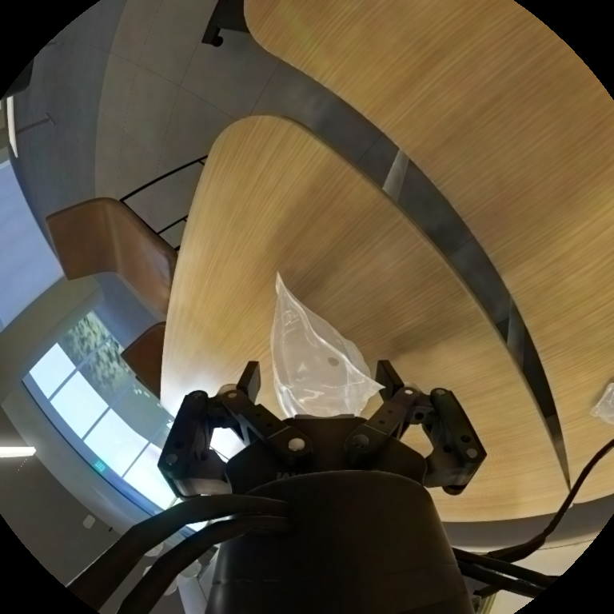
Q: Estimate how far from the lens point (x=324, y=259) is. I need it in inches.
A: 6.3
Q: So how far away from us is the chair near (x=93, y=232) in this picture in inches?
A: 29.1
Q: How far is point (x=432, y=423) from where the picture was taken in inches?
A: 5.0
Q: From where the camera sits, does point (x=540, y=337) lie nearer than point (x=217, y=192)? Return a boolean.
A: True
